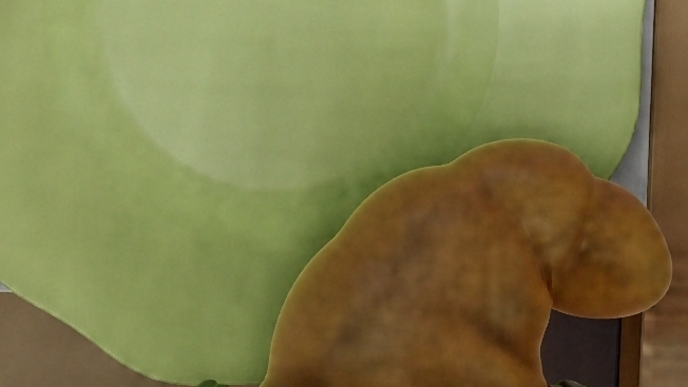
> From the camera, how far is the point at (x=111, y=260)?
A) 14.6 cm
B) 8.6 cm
A) 14.6 cm
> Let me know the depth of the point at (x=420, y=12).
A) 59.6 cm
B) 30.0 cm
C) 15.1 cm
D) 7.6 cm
C) 15.1 cm
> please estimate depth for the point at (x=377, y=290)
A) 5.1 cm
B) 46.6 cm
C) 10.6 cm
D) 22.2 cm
C) 10.6 cm
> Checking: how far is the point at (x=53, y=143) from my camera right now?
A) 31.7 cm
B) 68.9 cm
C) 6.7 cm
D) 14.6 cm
D) 14.6 cm
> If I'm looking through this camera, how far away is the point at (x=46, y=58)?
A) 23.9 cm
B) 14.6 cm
B) 14.6 cm
